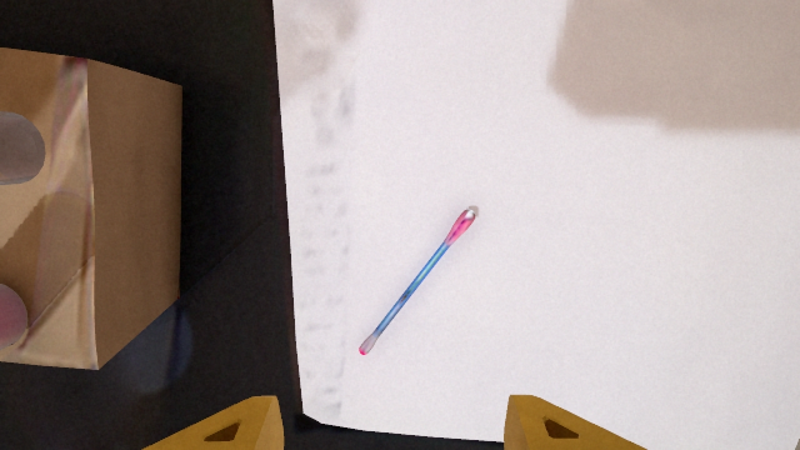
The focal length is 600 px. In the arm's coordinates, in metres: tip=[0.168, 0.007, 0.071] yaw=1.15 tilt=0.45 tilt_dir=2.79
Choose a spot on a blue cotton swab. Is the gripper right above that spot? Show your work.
Blue cotton swab: pixel (469, 220)
Going straight down, the gripper lands at: (408, 233)
Gap right in the picture ≈ 0.024 m
Gap up in the picture ≈ 0.007 m
Picture right, in the arm's axes = (cos(yaw), sin(yaw)) = (cos(1.15), sin(1.15)) = (0.408, 0.913)
Picture up, in the arm's axes = (-sin(yaw), cos(yaw)) = (-0.913, 0.408)
Move = gap right × picture right + gap up × picture up = 0.024 × (0.408, 0.913) + 0.007 × (-0.913, 0.408) = (0.003, 0.025) m
Target = tip + move = (0.168, 0.007) + (0.003, 0.025) = (0.171, 0.032) m
Distance to move = √(0.003² + 0.025²) = 0.025 m
Lined up (within 0.02 m)? 0.025 ≥ 0.02, so no
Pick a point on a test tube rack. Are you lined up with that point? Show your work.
Test tube rack: pixel (86, 275)
Going straight down, the gripper lands at: (408, 233)
Gap right in the picture ≈ -0.100 m
Gap up in the picture ≈ 0.001 m
Picture right, in the arm's axes = (cos(yaw), sin(yaw)) = (cos(1.15), sin(1.15)) = (0.408, 0.913)
Picture up, in the arm's axes = (-sin(yaw), cos(yaw)) = (-0.913, 0.408)
Move = gap right × picture right + gap up × picture up = -0.100 × (0.408, 0.913) + 0.001 × (-0.913, 0.408) = (-0.042, -0.091) m
Target = tip + move = (0.168, 0.007) + (-0.042, -0.091) = (0.126, -0.084) m
Distance to move = √((-0.042)² + (-0.091)²) = 0.100 m
Lined up (within 0.02 m)? 0.100 ≥ 0.02, so no
